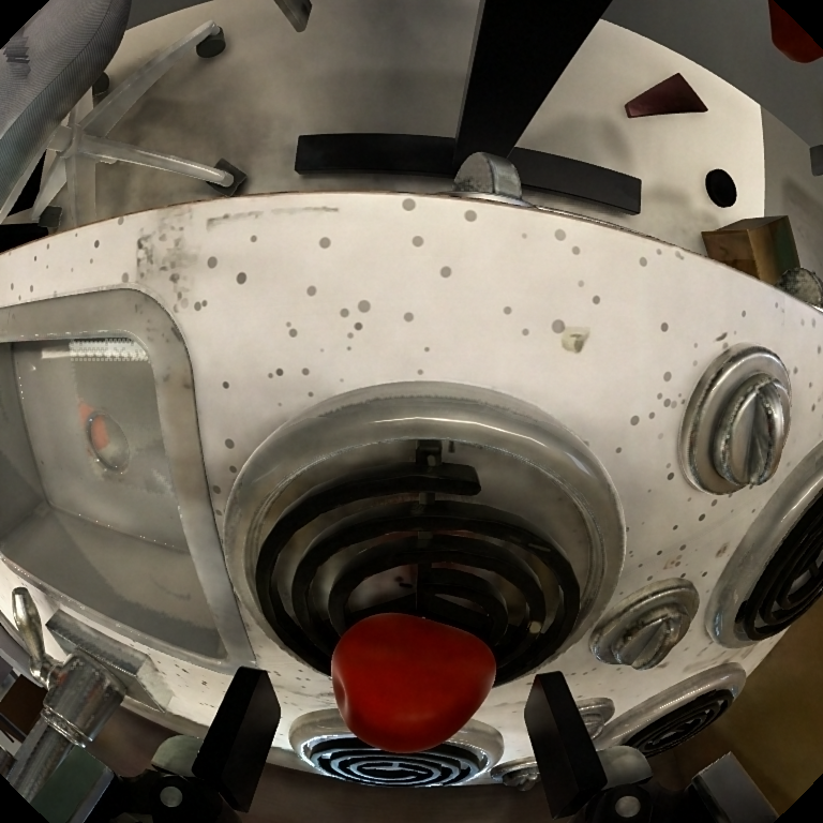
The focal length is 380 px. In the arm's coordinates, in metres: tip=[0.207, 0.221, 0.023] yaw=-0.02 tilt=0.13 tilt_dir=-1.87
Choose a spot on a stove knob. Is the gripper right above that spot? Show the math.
Stove knob: pixel (763, 442)
Spot straight below the gripper: (405, 621)
Error right in the picture ~ 0.108 m
Error up in the picture ~ 0.061 m
Picture right, in the arm's axes = (cos(yaw), sin(yaw)) = (cos(-0.02), sin(-0.02)) = (1.000, -0.020)
Picture up, in the arm's axes = (-sin(yaw), cos(yaw)) = (0.020, 1.000)
Move = error right * picture right + error up * picture up = 0.108 * (1.000, -0.020) + 0.061 * (0.020, 1.000) = (0.109, 0.059) m
Goal = tip + move = (0.207, 0.221) + (0.109, 0.059) = (0.316, 0.280) m
Length of the move = sqrt(0.109**2 + 0.059**2) = 0.124 m
Lined up (within 0.02 m)? 0.124 >= 0.02, so no
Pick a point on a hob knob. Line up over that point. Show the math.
Hob knob: pixel (655, 634)
Spot straight below the gripper: (405, 621)
Error right in the picture ~ 0.100 m
Error up in the picture ~ -0.025 m
Picture right, in the arm's axes = (cos(yaw), sin(yaw)) = (cos(-0.02), sin(-0.02)) = (1.000, -0.020)
Picture up, in the arm's axes = (-sin(yaw), cos(yaw)) = (0.020, 1.000)
Move = error right * picture right + error up * picture up = 0.100 * (1.000, -0.020) + (-0.025) * (0.020, 1.000) = (0.100, -0.027) m
Goal = tip + move = (0.207, 0.221) + (0.100, -0.027) = (0.307, 0.194) m
Length of the move = sqrt(0.100**2 + (-0.027)**2) = 0.104 m
Lined up before moving (within 0.02 m)? 0.104 >= 0.02, so no
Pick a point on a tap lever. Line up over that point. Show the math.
Tap lever: pixel (26, 596)
Spot straight below the gripper: (405, 621)
Error right in the picture ~ -0.242 m
Error up in the picture ~ -0.056 m (measured in the arm's xy plane; from this camera angle, the point appears above the landing spot)
Picture right, in the arm's axes = (cos(yaw), sin(yaw)) = (cos(-0.02), sin(-0.02)) = (1.000, -0.020)
Picture up, in the arm's axes = (-sin(yaw), cos(yaw)) = (0.020, 1.000)
Move = error right * picture right + error up * picture up = -0.242 * (1.000, -0.020) + (-0.056) * (0.020, 1.000) = (-0.243, -0.051) m
Goal = tip + move = (0.207, 0.221) + (-0.243, -0.051) = (-0.036, 0.170) m
Length of the move = sqrt((-0.243)**2 + (-0.051)**2) = 0.248 m
Lined up before moving (within 0.02 m)? 0.248 >= 0.02, so no
